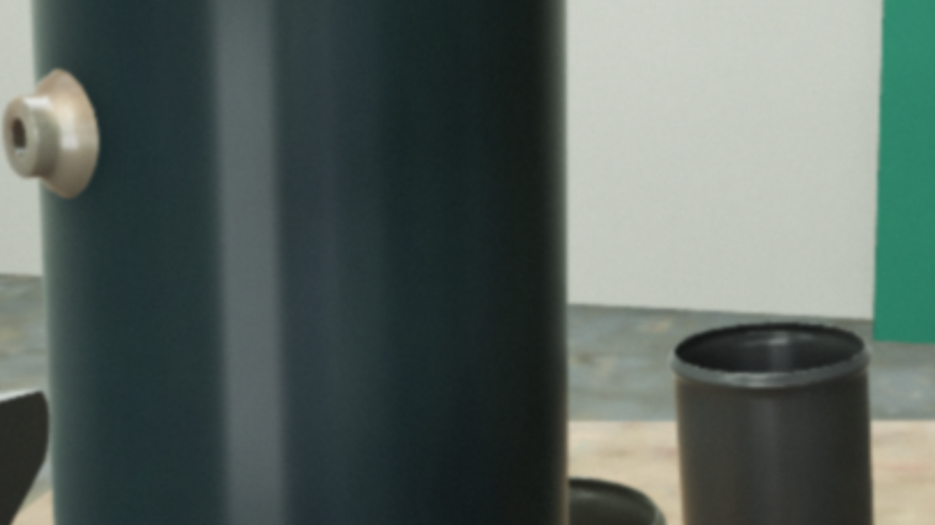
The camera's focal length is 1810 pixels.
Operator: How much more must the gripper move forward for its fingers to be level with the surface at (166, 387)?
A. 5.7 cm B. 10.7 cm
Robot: A
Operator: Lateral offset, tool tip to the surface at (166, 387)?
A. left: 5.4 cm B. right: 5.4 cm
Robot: A
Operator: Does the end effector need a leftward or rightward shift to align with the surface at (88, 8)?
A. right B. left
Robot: B
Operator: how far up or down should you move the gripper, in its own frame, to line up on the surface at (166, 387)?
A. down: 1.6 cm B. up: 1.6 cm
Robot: A
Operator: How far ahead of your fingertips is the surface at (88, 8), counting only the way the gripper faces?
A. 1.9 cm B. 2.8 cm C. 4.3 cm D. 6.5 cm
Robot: D
